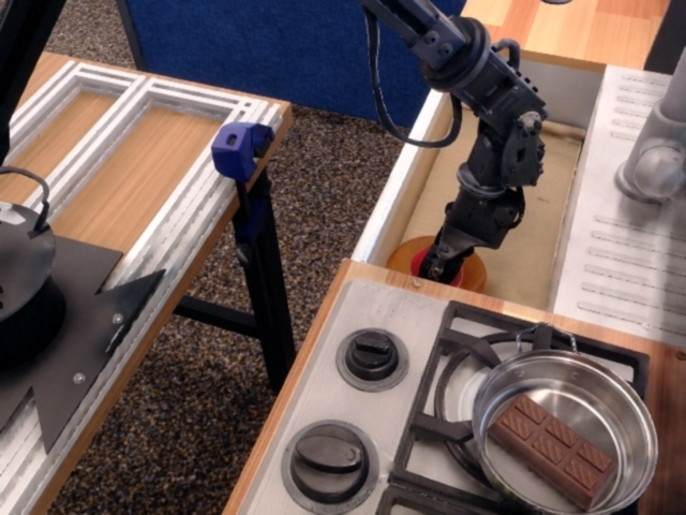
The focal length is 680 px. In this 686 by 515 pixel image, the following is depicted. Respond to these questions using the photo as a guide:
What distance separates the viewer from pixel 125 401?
1.05m

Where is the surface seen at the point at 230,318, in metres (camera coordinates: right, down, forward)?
(-0.157, 0.085, 0.950)

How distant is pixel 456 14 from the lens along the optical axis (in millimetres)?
1167

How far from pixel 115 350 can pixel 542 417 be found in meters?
0.28

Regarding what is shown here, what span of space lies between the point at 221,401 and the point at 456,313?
2.148 feet

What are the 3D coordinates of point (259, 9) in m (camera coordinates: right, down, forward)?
(-0.160, -0.477, 1.304)

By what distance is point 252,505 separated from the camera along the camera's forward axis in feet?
1.30

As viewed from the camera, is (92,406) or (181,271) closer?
(92,406)

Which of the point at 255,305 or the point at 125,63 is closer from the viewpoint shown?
the point at 255,305

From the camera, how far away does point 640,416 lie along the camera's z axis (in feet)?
1.24

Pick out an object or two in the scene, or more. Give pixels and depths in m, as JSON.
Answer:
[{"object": "stove knob", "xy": [334, 472], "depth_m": 0.394}, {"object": "brown chocolate bar", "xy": [568, 455], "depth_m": 0.377}]

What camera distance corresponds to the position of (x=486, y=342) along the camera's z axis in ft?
1.45

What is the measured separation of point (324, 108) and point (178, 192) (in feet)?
3.02

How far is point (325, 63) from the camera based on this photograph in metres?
1.34

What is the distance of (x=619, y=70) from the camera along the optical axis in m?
0.67

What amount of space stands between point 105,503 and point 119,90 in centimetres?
59.1

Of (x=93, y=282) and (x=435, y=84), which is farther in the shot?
(x=93, y=282)

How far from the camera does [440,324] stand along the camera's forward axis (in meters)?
0.47
